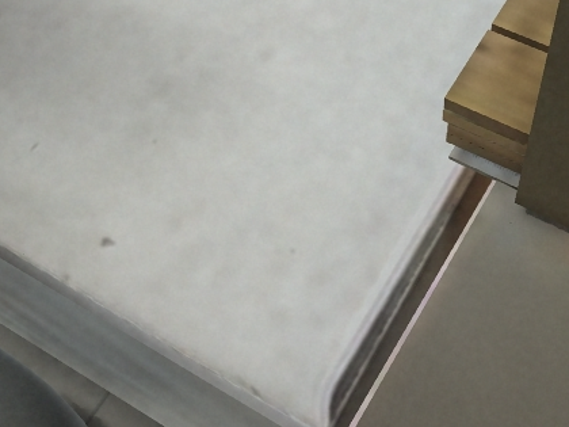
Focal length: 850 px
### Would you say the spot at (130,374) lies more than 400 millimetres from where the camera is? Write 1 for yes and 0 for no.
1

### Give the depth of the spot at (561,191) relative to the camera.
Its depth is about 247 millimetres.

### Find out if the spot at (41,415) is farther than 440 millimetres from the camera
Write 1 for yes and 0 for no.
1

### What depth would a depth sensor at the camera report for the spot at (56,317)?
The camera is 797 millimetres from the spot at (56,317).

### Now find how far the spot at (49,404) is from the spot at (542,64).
Roughly 971 millimetres in a straight line.

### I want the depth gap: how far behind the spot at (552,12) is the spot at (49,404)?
Looks like 840 millimetres.

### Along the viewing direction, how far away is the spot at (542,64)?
I'd say 263 millimetres.

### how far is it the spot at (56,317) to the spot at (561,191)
I'd say 629 millimetres.

